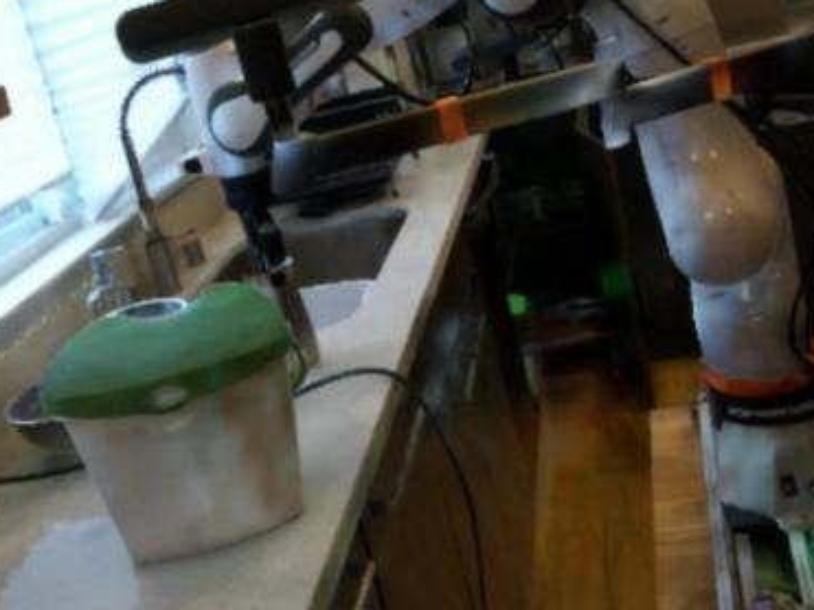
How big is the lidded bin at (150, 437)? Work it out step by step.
True size ≈ 26.3 cm
Opposite edges: (153, 316), (221, 548)
Size in the image = √((221 − 153)² + (548 − 316)²) = 242 px
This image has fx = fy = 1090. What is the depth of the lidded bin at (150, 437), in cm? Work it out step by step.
Distance from the camera = focal length × true size / size in the image = 1090 × 26.3 / 242 = 118.5 cm
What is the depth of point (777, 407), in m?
1.144
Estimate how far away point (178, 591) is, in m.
1.116
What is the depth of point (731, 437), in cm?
119.1
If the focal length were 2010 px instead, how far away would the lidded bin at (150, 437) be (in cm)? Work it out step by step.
Distance from the camera = focal length × true size / size in the image = 2010 × 26.3 / 242 = 218.4 cm
